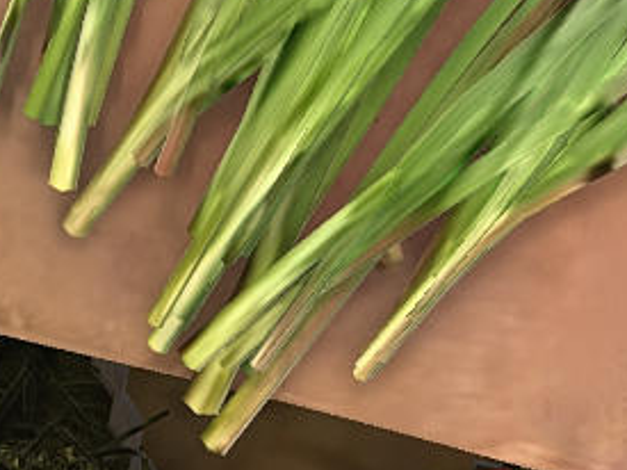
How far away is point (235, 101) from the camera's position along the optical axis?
1.107ft

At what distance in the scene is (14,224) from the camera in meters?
0.34

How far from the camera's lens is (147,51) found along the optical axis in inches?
13.17

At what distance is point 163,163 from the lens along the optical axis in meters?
0.32

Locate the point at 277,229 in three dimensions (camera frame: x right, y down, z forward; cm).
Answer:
(-1.1, -0.2, 33.0)

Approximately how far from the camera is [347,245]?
0.32 m

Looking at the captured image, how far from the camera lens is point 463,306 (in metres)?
0.35

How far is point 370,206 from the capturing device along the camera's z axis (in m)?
0.32

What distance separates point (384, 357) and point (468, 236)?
4.3 cm

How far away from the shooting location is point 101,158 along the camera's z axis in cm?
33.8

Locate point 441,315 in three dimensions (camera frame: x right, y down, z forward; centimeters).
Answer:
(3.8, 2.4, 34.8)

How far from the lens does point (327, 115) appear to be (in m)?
0.32

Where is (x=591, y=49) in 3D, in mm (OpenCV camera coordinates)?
(80, -53, 328)
